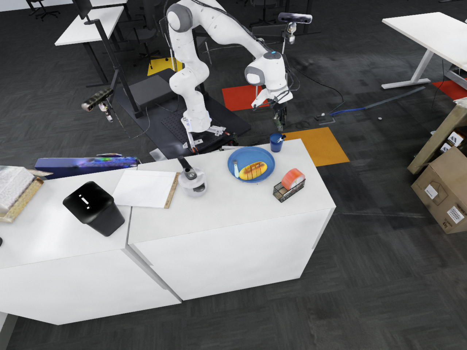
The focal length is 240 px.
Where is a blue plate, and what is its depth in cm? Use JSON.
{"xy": [251, 155], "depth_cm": 128.5}
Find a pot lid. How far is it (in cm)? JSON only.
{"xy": [192, 177], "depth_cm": 107.4}
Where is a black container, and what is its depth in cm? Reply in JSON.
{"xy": [107, 225], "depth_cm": 98.9}
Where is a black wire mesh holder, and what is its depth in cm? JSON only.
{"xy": [280, 199], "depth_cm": 107.8}
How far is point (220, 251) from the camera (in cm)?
121.6
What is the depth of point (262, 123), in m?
3.11
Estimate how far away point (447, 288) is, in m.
1.75
